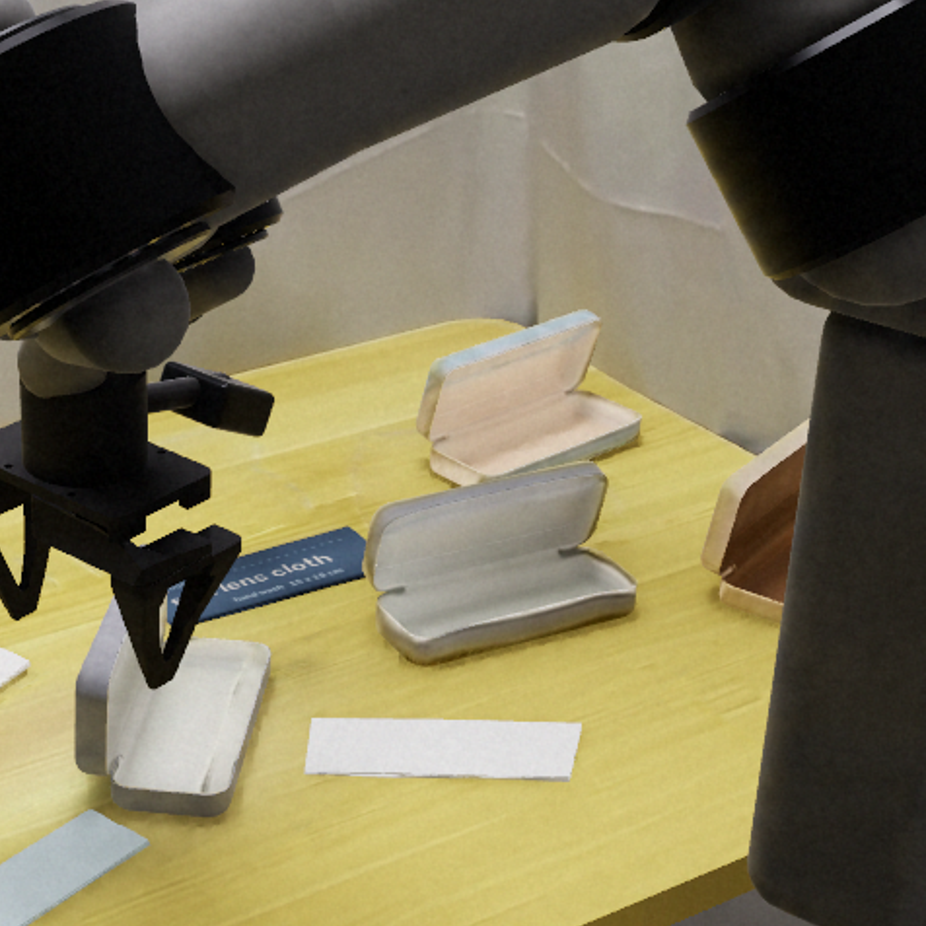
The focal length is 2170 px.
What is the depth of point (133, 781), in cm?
115.3
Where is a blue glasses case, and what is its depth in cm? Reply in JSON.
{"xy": [524, 428], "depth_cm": 154.6}
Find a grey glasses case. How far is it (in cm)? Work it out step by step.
Pixel: (471, 557)
Opposite edges: (476, 483), (516, 643)
Size in the image = sqrt((516 - 476)**2 + (643 - 483)**2) = 165 px
True size ~ 9.8 cm
Depth = focal length * true size / size in the image = 2170 * 9.8 / 165 = 128.9 cm
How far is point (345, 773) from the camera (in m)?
1.166
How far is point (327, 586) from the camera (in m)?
1.345
